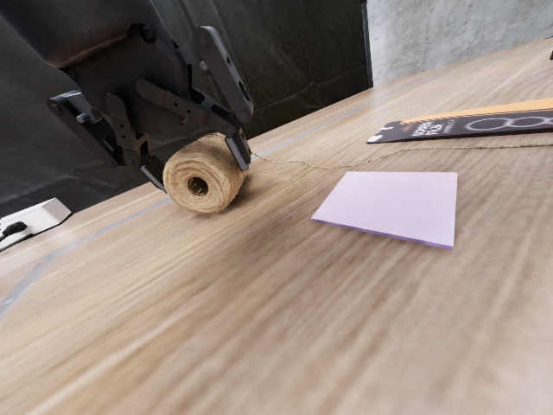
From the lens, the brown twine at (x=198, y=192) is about 18 centimetres away.
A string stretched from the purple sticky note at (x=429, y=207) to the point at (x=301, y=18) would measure 82 centimetres.
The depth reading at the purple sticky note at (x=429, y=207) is 11 centimetres.
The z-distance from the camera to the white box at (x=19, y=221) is 34 centimetres.
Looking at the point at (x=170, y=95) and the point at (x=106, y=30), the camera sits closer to the point at (x=106, y=30).
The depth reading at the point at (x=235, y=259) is 12 centimetres.
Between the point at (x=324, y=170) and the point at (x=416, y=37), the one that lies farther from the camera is the point at (x=416, y=37).
